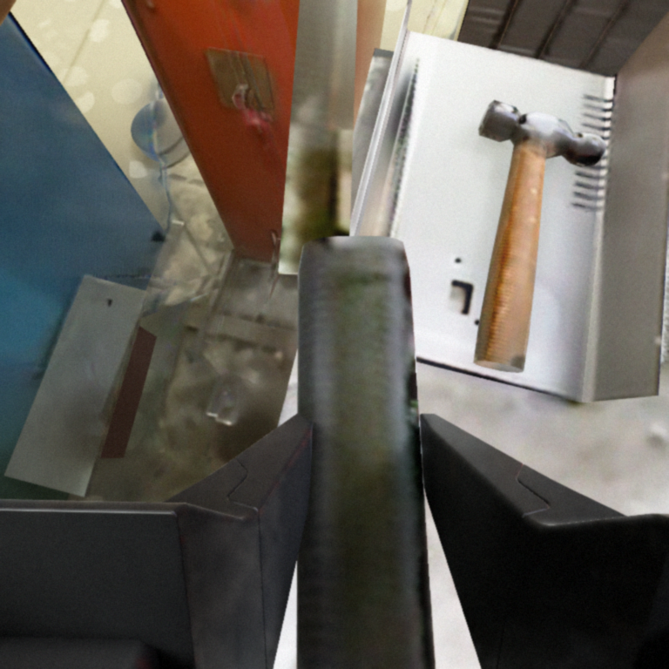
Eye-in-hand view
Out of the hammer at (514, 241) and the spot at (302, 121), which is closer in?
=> spot at (302, 121)
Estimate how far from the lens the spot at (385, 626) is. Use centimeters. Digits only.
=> 8.7
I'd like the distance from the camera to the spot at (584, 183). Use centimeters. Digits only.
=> 28.2
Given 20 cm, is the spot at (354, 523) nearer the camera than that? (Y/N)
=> Y
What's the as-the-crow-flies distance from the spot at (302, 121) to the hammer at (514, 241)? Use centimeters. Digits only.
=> 16.7
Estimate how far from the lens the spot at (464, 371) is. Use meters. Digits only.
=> 0.251
